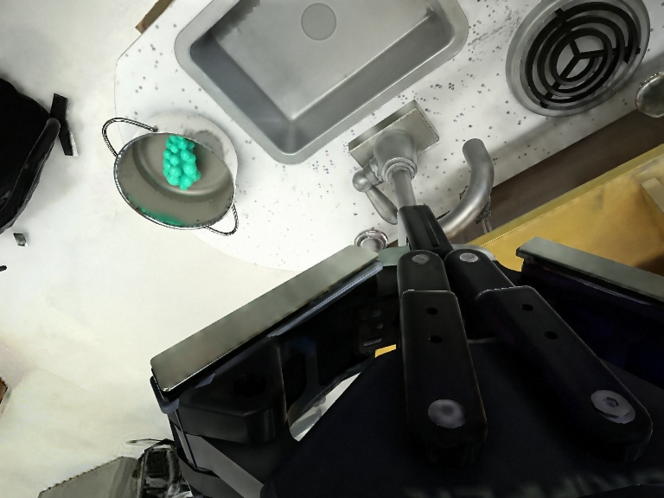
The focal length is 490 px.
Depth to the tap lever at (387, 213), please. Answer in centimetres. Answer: 56.1 centimetres
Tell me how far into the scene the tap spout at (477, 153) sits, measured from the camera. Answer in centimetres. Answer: 41.1 centimetres
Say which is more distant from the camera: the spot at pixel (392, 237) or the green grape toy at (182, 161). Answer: the spot at pixel (392, 237)
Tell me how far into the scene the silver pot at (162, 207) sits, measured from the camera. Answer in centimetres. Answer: 58.3 centimetres
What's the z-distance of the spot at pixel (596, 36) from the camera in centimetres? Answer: 48.0 centimetres
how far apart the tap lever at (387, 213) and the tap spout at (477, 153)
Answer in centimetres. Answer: 16.5 centimetres
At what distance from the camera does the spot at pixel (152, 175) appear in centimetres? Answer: 59.1 centimetres
